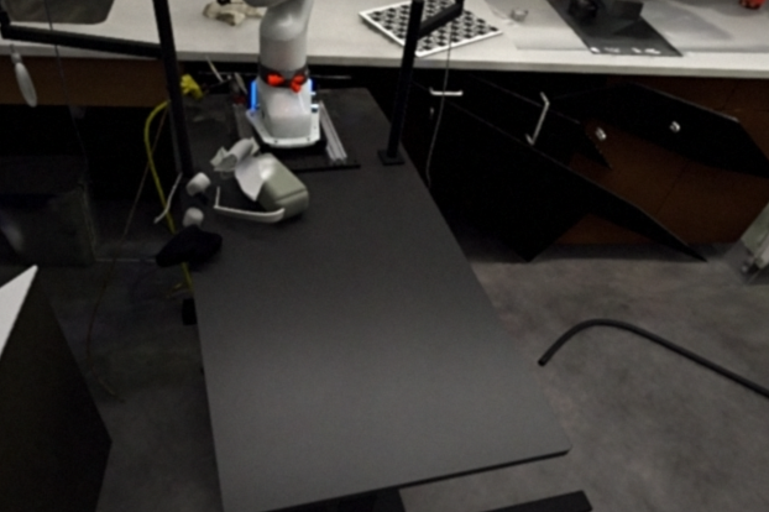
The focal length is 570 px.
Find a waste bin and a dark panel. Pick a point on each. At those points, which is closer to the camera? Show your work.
Waste bin: pixel (45, 186), depth: about 215.7 cm
Dark panel: pixel (605, 27), depth: about 195.1 cm
Comparison: 195.1 < 215.7
Answer: dark panel
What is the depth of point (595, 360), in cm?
210.3
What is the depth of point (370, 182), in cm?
137.1
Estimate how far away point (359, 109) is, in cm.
159.3
